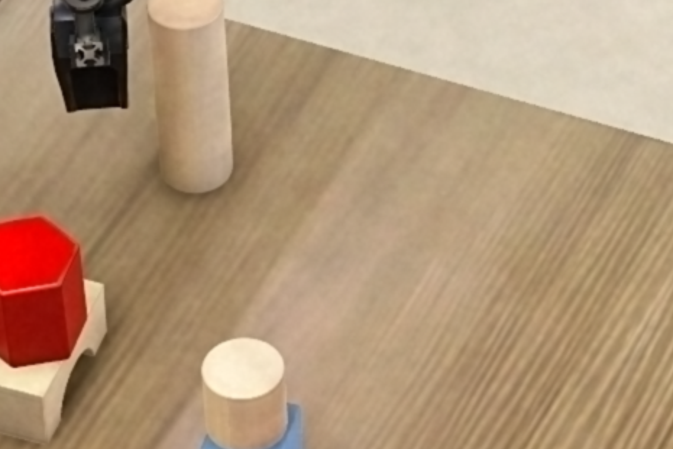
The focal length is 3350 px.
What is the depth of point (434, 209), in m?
1.32
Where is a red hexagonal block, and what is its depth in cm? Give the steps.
Location: (20, 278)
Edges: (17, 220), (38, 363)
Apparent size = √((38 - 17)² + (363 - 220)²) = 145 px
Actual size ≈ 5.3 cm
Depth = focal length × actual size / apparent size = 3350 × 5.3 / 145 = 122.4 cm
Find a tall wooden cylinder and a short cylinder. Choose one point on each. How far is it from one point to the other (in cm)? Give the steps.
Tall wooden cylinder: at (200, 125), depth ≈ 130.5 cm
Short cylinder: at (248, 425), depth ≈ 115.4 cm
Gap across the image ≈ 11.4 cm
Depth gap = 130.5 - 115.4 = 15.1 cm
Total distance = √(gap across the image² + depth gap²) = √(11.4² + 15.1²) = 18.9 cm
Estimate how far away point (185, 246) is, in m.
1.31
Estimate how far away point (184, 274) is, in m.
1.30
